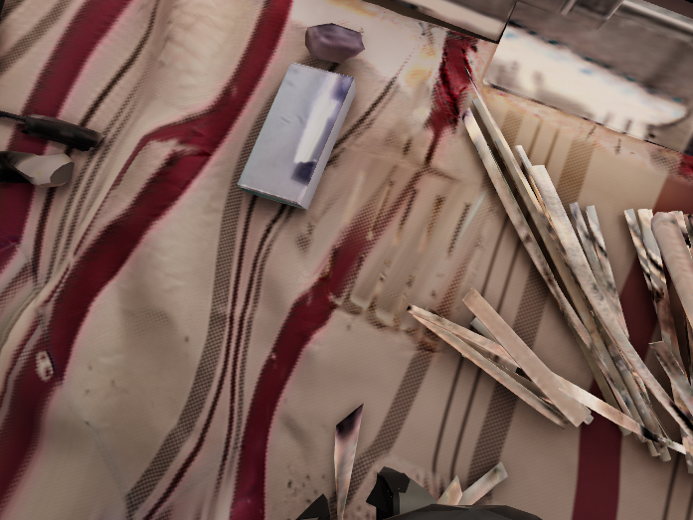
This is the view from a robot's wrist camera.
viewer distance to the short strip at 343,454:
203 mm
depth at the strip handful at 603,344:
201 mm
the surface at 315,144 depth estimate:
219 mm
